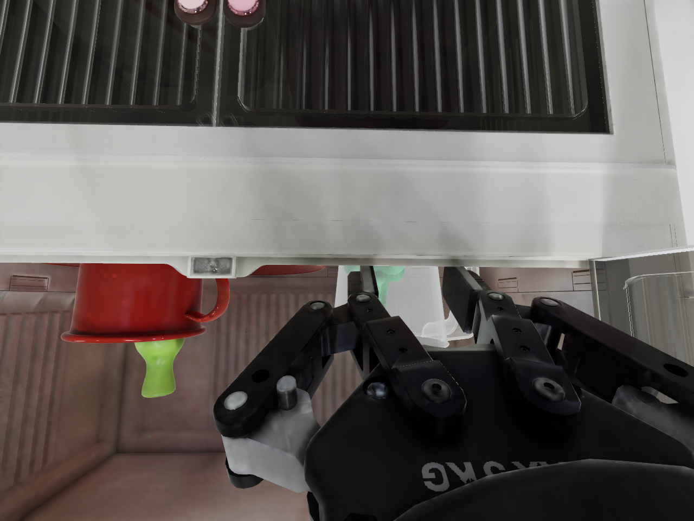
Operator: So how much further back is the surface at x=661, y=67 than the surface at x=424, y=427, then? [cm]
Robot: 9.0 cm
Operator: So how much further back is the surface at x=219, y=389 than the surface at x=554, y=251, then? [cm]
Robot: 26.5 cm
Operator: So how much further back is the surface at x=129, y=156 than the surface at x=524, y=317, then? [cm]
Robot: 2.4 cm
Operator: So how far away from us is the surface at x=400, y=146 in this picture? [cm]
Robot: 14.6 cm
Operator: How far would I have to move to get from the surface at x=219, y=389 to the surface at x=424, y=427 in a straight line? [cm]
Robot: 41.2 cm
